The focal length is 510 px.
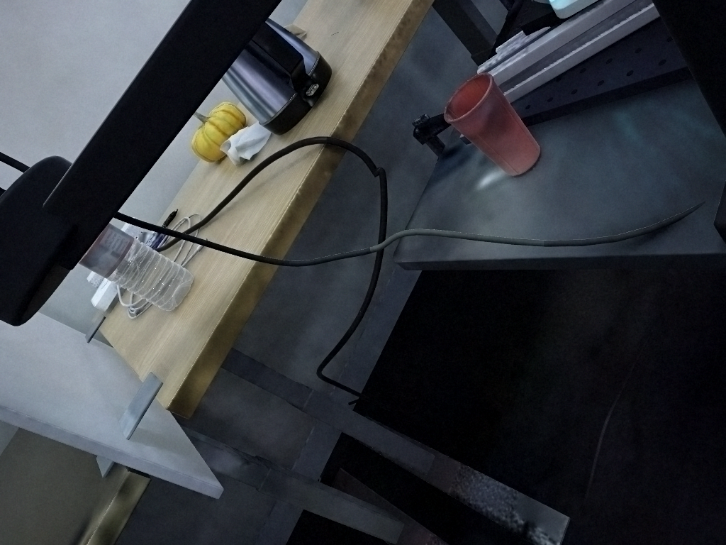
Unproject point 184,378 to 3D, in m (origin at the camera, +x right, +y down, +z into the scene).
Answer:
(-0.188, 0.112, 0.534)

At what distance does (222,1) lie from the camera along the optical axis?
0.17 metres

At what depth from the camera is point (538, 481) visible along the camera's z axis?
107.0cm

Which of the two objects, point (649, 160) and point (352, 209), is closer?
point (649, 160)

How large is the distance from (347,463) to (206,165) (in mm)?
951

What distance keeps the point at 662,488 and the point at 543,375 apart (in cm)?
34.6

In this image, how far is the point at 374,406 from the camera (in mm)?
1573

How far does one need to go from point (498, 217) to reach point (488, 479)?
2.718ft

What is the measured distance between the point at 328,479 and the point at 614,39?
1421 millimetres

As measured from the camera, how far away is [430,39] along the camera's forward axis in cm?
177.1

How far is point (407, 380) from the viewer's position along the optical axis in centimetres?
153.1

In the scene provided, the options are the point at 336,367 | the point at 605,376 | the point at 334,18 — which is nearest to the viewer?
the point at 334,18

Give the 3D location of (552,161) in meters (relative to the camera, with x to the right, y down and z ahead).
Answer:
(0.168, -0.099, 0.450)

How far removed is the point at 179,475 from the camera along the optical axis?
1.768 ft

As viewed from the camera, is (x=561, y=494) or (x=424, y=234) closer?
(x=424, y=234)

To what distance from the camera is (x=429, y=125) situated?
593 mm

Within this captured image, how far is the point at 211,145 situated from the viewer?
3.307 ft
